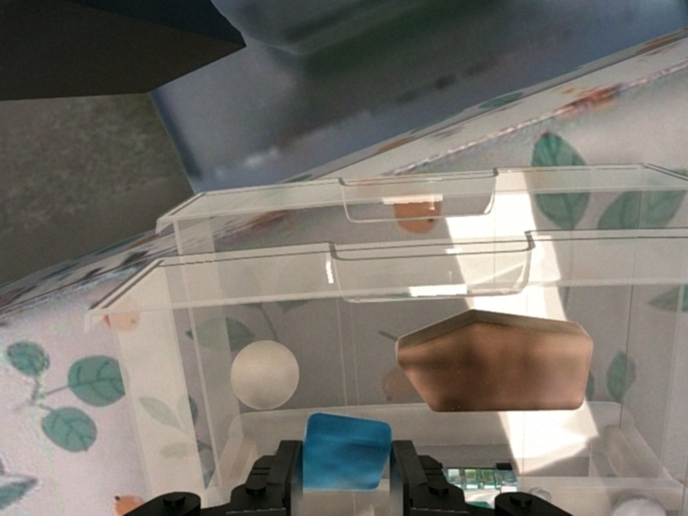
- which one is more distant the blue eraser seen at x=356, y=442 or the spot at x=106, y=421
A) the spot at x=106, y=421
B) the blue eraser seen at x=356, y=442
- A
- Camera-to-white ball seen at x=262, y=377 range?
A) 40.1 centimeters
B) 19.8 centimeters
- B
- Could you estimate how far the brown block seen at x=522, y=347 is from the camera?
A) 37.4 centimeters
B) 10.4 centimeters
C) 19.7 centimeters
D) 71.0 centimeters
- C
